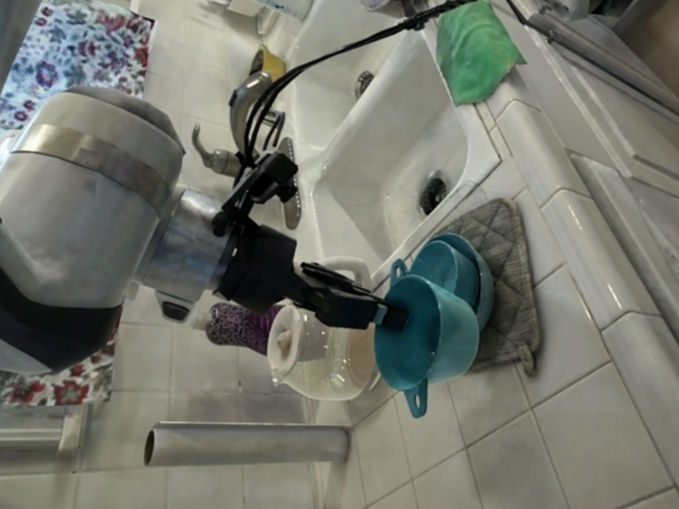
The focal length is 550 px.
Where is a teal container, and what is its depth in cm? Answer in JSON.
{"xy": [409, 362], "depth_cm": 51.6}
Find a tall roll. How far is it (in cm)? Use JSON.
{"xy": [223, 441], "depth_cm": 72.5}
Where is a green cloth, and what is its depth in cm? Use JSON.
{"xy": [478, 67], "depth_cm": 75.9}
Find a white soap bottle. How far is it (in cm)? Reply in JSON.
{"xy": [302, 3], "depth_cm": 137.9}
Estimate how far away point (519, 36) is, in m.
0.958
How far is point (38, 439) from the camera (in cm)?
69.2
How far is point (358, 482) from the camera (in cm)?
79.1
